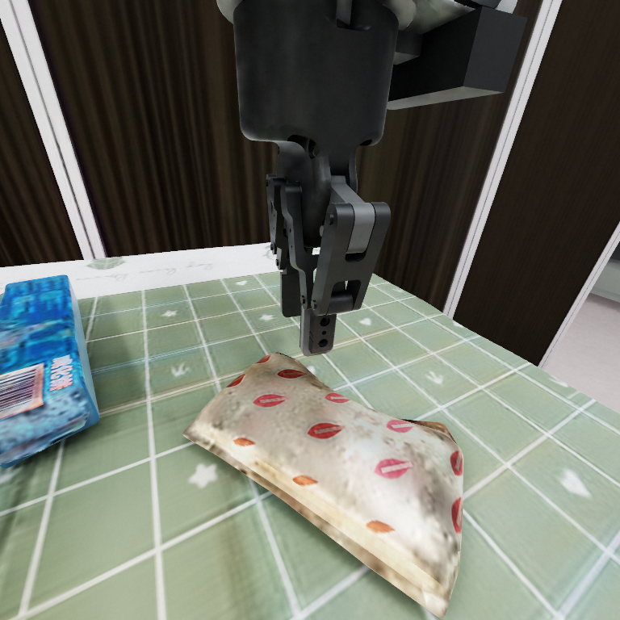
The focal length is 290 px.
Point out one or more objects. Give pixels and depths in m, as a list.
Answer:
- gold package (306, 439): 0.156 m

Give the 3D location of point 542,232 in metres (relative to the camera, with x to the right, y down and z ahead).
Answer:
(0.726, -0.243, 0.889)

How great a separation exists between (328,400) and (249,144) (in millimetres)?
608

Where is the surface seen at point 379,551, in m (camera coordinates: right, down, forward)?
(0.030, 0.104, 0.123)

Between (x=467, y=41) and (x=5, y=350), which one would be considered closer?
(x=467, y=41)

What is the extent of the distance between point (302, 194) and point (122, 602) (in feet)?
0.643

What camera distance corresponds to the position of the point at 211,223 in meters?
0.684

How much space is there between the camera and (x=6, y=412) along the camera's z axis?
0.148 meters

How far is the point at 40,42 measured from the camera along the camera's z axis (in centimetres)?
51.2

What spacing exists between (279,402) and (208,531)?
2.79 inches

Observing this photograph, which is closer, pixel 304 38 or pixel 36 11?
pixel 304 38

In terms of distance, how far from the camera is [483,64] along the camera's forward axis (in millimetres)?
122

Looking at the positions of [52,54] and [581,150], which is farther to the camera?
[581,150]

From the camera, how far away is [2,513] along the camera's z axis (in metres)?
0.142

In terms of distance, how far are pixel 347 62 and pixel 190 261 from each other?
1.337ft

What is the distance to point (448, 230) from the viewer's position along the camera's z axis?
830 millimetres

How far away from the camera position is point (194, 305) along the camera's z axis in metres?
0.335

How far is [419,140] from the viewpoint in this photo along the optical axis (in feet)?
2.191
